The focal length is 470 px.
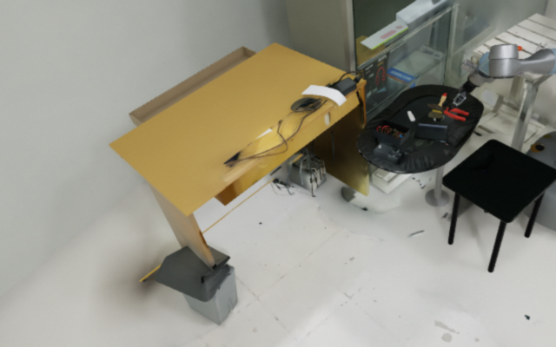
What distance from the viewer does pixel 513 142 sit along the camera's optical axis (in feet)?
8.037

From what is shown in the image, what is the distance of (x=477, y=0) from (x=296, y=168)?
4.486 feet

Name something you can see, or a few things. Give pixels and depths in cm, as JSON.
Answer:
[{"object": "grey trash bin", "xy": [213, 310], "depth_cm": 210.4}, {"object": "power adapter", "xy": [345, 88], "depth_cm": 200.7}, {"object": "yellow-brown wooden furniture", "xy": [248, 179], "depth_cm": 185.4}, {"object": "black rectangular cover", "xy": [433, 135], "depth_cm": 217.2}]

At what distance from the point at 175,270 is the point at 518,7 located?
2616 millimetres

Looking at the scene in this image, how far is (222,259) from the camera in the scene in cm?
200.8

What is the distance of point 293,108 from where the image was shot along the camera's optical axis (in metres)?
2.007

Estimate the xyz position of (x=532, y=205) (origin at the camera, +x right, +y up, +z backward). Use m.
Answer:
(1.180, -0.147, -2.173)

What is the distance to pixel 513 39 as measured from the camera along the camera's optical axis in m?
2.373

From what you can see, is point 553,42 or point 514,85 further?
point 514,85

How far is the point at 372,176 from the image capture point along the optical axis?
102.71 inches

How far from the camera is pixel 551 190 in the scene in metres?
2.102

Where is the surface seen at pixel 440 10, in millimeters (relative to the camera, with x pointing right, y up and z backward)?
(824, 824, -2377)

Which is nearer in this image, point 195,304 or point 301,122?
point 301,122

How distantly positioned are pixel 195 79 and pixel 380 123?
3.178 feet

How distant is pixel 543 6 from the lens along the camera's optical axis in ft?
10.475

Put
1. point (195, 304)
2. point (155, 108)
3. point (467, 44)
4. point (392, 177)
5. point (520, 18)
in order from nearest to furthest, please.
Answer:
point (195, 304)
point (155, 108)
point (392, 177)
point (467, 44)
point (520, 18)

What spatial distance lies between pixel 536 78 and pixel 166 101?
175.7 cm

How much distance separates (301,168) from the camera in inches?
102.33
